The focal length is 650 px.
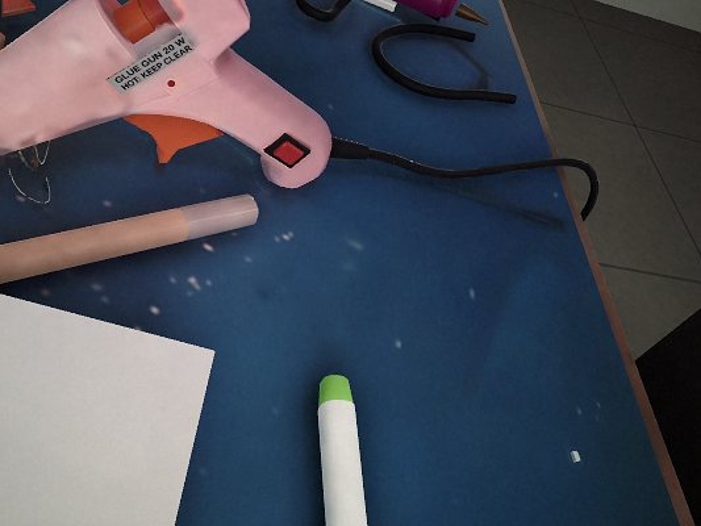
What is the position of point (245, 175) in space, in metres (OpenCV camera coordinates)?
(-0.044, -0.037, 0.274)

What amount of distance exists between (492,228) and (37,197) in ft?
0.63

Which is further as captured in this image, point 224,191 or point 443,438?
point 224,191

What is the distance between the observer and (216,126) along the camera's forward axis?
23.1 centimetres

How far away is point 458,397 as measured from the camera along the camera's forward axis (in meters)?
0.24

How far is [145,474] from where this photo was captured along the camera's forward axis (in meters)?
0.15

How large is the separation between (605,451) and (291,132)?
6.51 inches

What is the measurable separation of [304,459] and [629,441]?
0.13 metres

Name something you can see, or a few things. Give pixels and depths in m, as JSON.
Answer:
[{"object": "pink glue gun", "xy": [158, 80], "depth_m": 0.203}, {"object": "white marker", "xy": [337, 425], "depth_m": 0.201}]

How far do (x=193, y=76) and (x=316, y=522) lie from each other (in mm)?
141

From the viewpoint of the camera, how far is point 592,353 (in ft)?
0.90

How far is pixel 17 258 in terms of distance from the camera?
0.666ft

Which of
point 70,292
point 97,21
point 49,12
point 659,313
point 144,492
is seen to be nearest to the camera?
point 144,492

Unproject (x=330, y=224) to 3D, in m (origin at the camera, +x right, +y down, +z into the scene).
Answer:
(-0.008, -0.016, 0.272)

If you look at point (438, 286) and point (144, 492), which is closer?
point (144, 492)

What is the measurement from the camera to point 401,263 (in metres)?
0.27

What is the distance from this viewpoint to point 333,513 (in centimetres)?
18.6

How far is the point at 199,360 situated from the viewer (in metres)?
0.17
